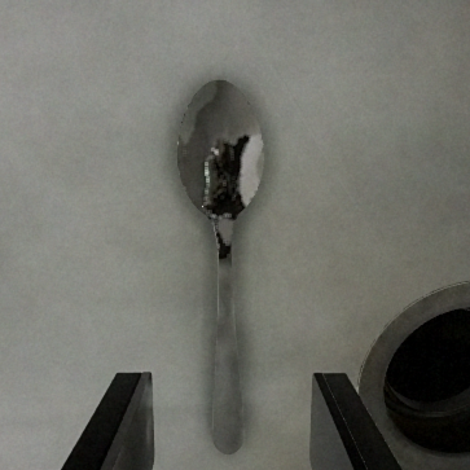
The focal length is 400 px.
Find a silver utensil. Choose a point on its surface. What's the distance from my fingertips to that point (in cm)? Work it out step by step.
Where the fingertips would meet: at (226, 416), depth ≈ 8.6 cm
Silver utensil: at (232, 157), depth ≈ 16.8 cm
Forward = object depth - fingertip depth = 16.8 - 8.6 = 8.2 cm
Right of the fingertips ≈ 0.3 cm
Down from the fingertips ≈ -7.5 cm
Straight-line distance = sqrt(forward^2 + right^2 + down^2) = sqrt(8.2^2 + 0.3^2 + (-7.5)^2) = 11.1 cm
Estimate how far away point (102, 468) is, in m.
0.056
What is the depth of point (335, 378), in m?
0.079
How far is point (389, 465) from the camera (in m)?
0.056
